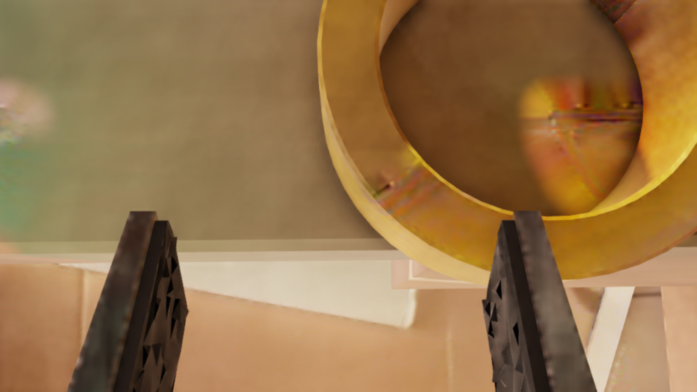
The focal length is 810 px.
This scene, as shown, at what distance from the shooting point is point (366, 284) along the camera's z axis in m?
0.659

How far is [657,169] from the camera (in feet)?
0.628

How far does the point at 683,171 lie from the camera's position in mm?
179

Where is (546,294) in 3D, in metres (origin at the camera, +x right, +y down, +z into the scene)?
(0.028, 0.014, 0.113)

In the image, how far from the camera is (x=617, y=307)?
658 millimetres

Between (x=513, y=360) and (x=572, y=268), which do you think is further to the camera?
(x=572, y=268)

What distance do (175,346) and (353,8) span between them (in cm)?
9.1

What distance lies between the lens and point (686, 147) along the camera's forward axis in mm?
181

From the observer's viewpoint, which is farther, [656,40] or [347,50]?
[656,40]

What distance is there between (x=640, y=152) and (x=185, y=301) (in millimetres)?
137

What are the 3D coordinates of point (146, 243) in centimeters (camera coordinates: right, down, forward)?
(-3.0, 0.7, 12.0)

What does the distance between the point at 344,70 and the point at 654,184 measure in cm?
7.3

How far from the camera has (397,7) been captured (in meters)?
0.214

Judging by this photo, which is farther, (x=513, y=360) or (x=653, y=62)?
(x=653, y=62)

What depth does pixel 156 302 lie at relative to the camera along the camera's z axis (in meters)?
0.115

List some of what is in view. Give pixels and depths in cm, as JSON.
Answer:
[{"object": "yellow roll", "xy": [461, 227], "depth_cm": 17.7}]

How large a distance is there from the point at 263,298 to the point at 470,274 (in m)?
0.475

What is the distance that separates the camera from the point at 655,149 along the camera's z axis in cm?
20.6
